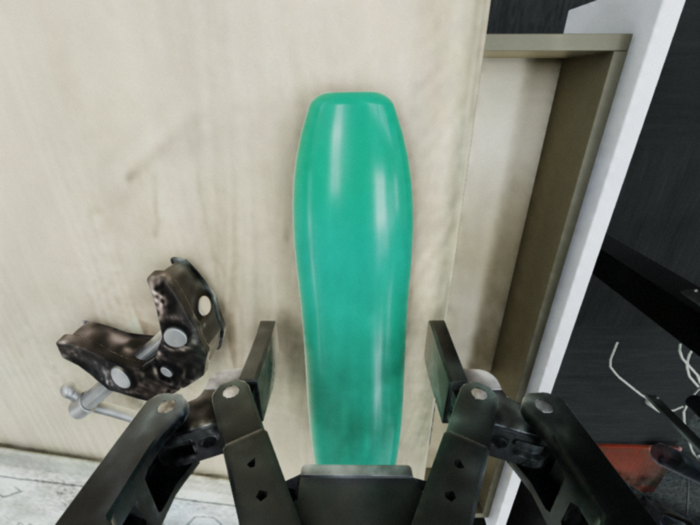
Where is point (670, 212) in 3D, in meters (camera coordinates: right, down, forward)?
(0.949, -0.146, 1.044)

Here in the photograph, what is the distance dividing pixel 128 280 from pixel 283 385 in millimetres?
92

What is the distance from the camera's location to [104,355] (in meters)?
0.16

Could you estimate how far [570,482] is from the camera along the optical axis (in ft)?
0.30

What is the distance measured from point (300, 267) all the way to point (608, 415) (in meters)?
1.80

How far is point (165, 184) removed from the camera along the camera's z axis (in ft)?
0.47

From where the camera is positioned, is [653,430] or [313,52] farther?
[653,430]

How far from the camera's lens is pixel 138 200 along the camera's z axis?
146mm

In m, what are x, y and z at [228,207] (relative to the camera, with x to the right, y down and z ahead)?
(-0.051, -0.023, 0.147)

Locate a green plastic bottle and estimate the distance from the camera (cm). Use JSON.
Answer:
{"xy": [361, 344], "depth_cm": 14.1}

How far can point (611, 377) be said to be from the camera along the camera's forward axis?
1.34 m

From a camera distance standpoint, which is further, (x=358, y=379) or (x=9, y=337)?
(x=9, y=337)

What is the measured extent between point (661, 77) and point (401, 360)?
1.17 meters

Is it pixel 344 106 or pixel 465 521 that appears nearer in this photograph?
pixel 465 521

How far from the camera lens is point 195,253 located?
157 millimetres

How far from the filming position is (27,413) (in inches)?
7.94

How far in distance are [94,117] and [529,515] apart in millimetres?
1714

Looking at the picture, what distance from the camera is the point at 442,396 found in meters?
0.13
